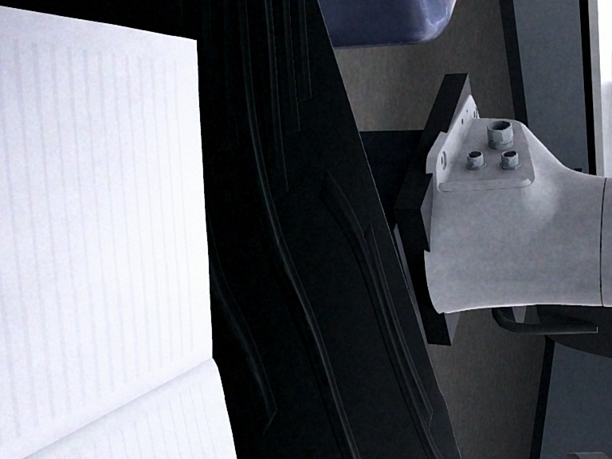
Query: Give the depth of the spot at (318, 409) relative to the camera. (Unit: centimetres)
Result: 49.6
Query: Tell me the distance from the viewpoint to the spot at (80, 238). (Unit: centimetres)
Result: 28.5
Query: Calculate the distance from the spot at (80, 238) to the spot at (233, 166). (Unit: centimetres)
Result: 12.1
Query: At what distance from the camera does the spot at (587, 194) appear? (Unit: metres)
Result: 0.621
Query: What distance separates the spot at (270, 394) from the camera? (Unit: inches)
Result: 17.1
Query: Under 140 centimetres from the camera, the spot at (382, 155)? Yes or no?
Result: yes
